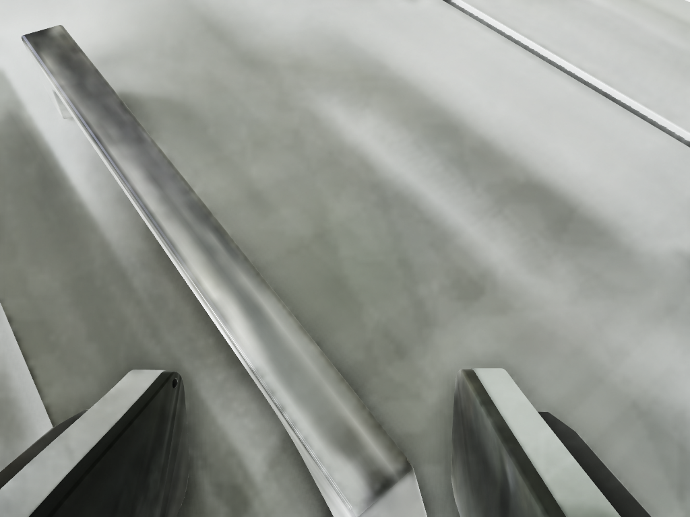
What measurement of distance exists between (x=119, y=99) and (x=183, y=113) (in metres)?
0.04

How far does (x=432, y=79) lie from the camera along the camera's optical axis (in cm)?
17.2

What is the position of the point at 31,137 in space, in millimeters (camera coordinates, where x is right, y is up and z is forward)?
(-95, 37, 146)

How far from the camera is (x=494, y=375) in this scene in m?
0.07

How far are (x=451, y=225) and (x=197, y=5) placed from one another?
0.14 m

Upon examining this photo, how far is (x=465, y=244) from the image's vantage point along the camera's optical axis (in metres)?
0.13

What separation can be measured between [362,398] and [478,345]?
3.0 cm

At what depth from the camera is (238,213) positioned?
5.18 inches

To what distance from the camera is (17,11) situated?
187 millimetres

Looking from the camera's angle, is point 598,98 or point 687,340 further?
point 598,98

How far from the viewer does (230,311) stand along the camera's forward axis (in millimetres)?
81

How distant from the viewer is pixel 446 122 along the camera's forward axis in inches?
6.23

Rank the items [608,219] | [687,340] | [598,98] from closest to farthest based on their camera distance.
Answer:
[687,340] → [608,219] → [598,98]

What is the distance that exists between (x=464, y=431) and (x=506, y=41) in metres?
0.17

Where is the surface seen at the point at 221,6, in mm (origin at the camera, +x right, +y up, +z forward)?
(-51, 103, 196)

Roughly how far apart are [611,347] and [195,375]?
0.313ft

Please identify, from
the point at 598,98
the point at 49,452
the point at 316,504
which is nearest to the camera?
the point at 49,452

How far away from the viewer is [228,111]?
0.515ft

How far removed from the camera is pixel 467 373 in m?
0.07

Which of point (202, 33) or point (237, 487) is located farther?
point (202, 33)

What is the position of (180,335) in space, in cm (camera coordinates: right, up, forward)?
(-3.8, -1.8, 10.9)

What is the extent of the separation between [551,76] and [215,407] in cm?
16.2
